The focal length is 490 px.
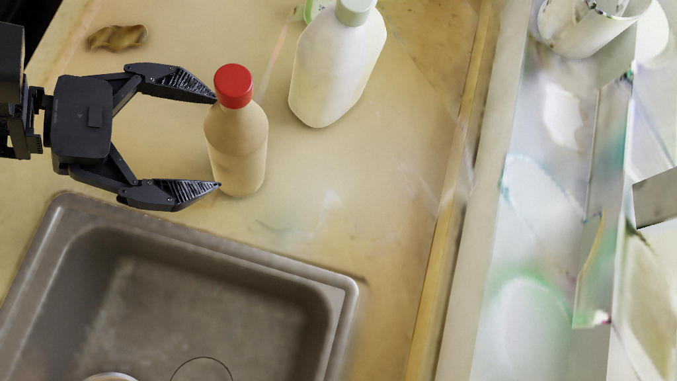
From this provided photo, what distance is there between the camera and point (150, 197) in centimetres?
46.6

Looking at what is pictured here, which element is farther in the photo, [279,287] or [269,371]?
[269,371]

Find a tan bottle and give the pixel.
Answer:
(238, 137)

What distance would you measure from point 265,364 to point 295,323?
0.073 metres

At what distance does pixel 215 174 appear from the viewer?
0.575m

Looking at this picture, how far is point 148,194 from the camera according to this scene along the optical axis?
0.466 metres

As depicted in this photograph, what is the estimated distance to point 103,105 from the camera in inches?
17.99

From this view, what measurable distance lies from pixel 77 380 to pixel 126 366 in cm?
6.4

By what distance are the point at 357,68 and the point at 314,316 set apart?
1.150ft

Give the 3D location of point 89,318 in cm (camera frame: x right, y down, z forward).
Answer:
(-35.0, 18.0, 69.6)

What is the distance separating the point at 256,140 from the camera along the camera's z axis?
18.97 inches

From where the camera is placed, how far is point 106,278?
715mm

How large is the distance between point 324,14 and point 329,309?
0.342 meters

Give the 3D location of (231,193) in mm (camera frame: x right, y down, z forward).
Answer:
(-133, 4, 613)

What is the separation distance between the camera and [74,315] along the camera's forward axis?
25.61 inches

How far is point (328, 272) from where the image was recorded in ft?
2.011

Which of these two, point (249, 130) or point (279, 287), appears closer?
point (249, 130)
